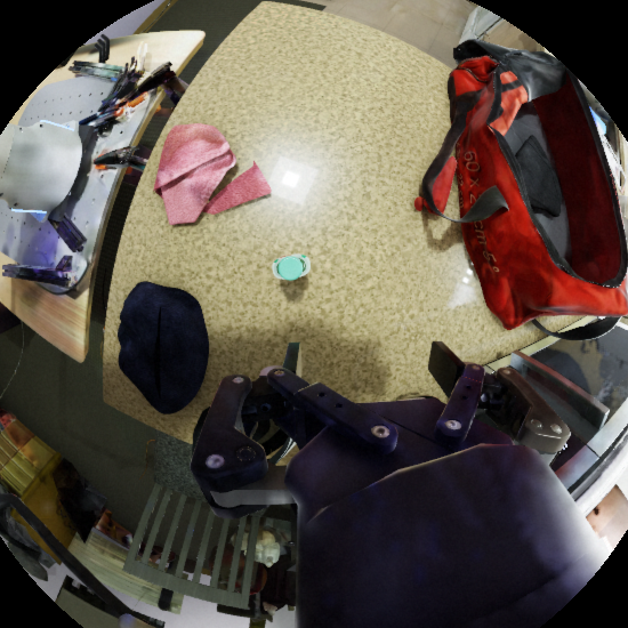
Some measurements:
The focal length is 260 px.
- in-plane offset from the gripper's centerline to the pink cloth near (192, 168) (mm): 190 left and 176 up
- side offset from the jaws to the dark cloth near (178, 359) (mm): 222 left
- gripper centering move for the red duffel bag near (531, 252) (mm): 229 right and 85 up
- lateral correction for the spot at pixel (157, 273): left
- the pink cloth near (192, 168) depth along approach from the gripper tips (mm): 149
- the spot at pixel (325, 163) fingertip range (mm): 266
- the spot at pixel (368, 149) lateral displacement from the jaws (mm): 38 right
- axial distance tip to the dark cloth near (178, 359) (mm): 123
